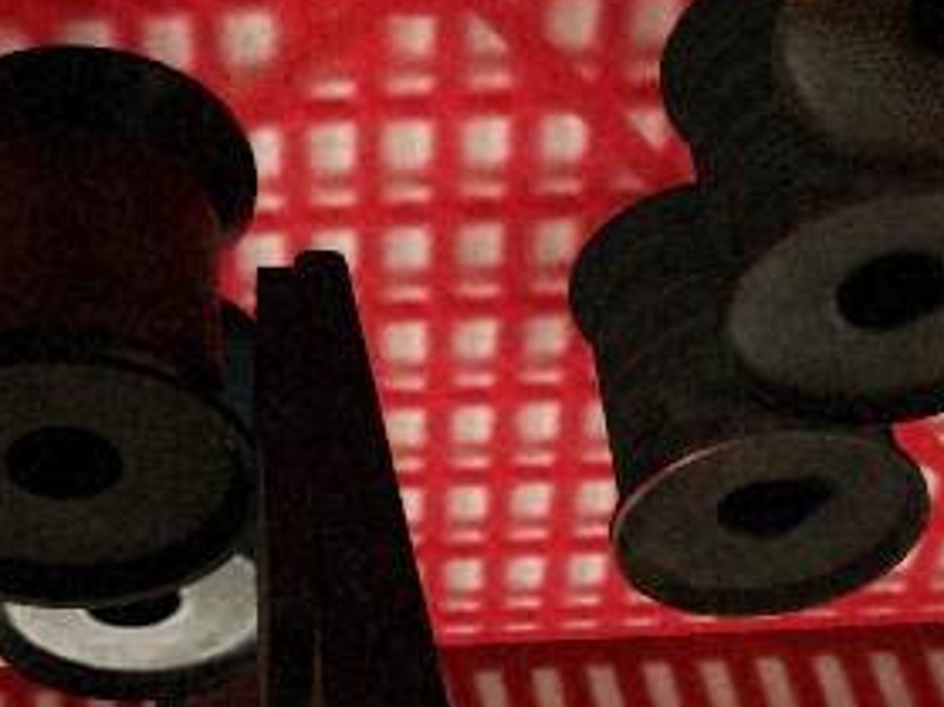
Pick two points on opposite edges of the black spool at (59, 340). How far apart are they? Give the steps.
True size ≈ 4.6 cm
Opposite edges: (59, 44), (59, 608)
Size in the image = 608 - 44 = 564 px
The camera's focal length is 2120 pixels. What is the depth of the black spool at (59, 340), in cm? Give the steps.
Distance from the camera = focal length * true size / size in the image = 2120 * 4.6 / 564 = 17.3 cm
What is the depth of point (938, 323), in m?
0.18
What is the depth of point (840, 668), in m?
0.27
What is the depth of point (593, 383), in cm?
23.8
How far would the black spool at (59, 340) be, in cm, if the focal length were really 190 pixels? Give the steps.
Distance from the camera = focal length * true size / size in the image = 190 * 4.6 / 564 = 1.5 cm
